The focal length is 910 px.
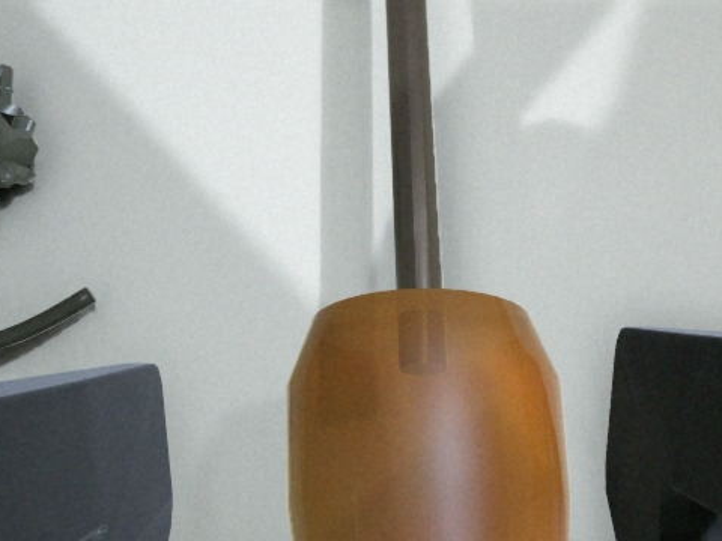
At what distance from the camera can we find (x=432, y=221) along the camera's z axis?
8.5 cm

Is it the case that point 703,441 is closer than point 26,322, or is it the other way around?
point 703,441

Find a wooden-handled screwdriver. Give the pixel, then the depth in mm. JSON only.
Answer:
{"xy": [400, 447], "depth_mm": 68}

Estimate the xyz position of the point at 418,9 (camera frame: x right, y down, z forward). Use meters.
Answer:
(0.006, -0.026, 0.093)

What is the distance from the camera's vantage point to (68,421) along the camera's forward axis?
53mm

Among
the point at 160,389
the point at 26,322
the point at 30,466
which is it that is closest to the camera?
the point at 30,466

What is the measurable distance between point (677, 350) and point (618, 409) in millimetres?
16

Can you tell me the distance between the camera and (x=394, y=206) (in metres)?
0.086

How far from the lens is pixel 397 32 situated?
91 millimetres

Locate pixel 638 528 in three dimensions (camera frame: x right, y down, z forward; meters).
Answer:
(0.020, 0.018, 0.064)

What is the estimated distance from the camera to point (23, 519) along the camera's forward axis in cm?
4.8

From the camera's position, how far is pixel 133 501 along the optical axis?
0.215 feet

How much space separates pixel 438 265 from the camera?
0.083m

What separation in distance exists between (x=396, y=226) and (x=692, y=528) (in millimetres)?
38

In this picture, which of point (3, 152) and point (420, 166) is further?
point (3, 152)

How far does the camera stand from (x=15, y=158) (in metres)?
0.123
